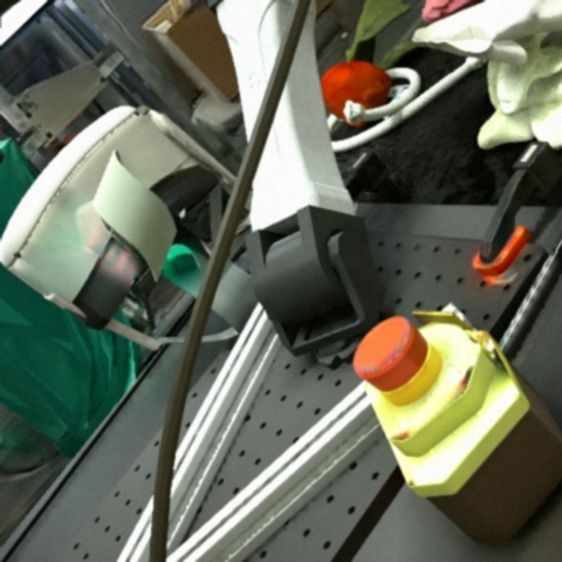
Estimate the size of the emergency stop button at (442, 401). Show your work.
Physical size ≈ 12.9 cm
Edges: (379, 324), (533, 513)
Apparent size = √((533 − 379)² + (513 − 324)²) = 244 px
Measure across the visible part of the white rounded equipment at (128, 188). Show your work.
Physical size ≈ 18.1 cm
Edges: (81, 320), (156, 112)
Apparent size = √((156 − 81)² + (320 − 112)²) = 221 px
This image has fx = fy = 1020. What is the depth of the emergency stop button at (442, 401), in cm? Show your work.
Distance = focal length × physical size / apparent size = 1020 × 12.9 / 244 = 53.9 cm
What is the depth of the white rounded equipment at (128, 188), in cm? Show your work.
Distance = focal length × physical size / apparent size = 1020 × 18.1 / 221 = 83.5 cm
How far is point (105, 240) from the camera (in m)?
0.802
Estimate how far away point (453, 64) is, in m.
1.194
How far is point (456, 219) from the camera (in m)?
0.805
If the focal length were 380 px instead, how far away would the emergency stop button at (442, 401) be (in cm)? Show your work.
Distance = focal length × physical size / apparent size = 380 × 12.9 / 244 = 20.1 cm
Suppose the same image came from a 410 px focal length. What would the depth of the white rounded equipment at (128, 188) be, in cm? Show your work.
Distance = focal length × physical size / apparent size = 410 × 18.1 / 221 = 33.6 cm
